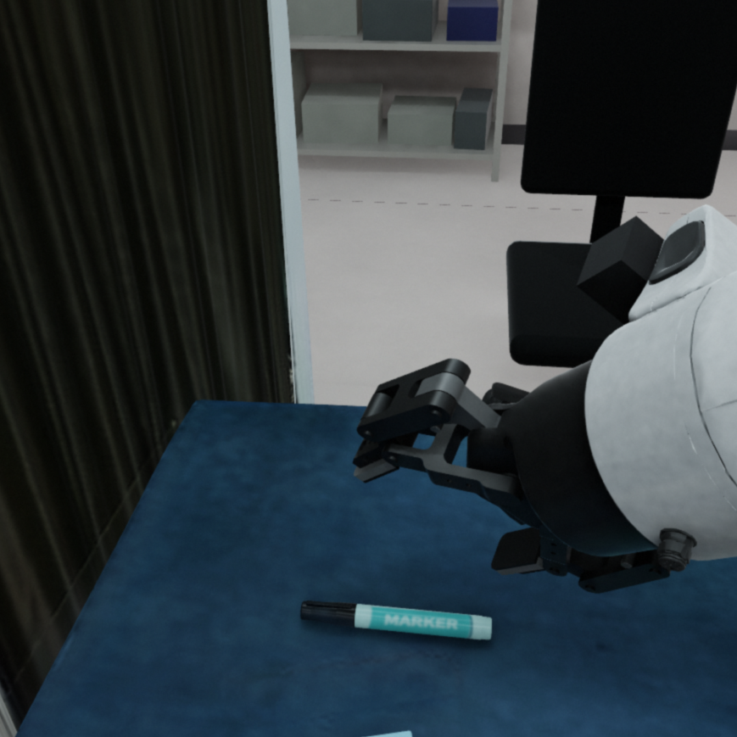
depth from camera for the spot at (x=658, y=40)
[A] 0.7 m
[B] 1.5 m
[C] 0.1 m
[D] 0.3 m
B

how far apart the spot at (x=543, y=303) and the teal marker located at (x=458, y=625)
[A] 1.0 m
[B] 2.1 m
A

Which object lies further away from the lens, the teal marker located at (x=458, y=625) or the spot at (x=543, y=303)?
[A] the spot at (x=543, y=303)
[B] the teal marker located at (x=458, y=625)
A

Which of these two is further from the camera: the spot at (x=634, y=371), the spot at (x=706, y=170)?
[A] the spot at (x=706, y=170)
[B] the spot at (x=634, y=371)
A

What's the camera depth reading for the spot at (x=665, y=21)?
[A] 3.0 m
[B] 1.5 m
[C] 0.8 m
B

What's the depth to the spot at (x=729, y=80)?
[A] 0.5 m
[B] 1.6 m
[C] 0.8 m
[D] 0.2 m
B

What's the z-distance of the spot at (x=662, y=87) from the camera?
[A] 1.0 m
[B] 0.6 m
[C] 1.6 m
C

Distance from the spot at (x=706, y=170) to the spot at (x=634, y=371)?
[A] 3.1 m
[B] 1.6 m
B

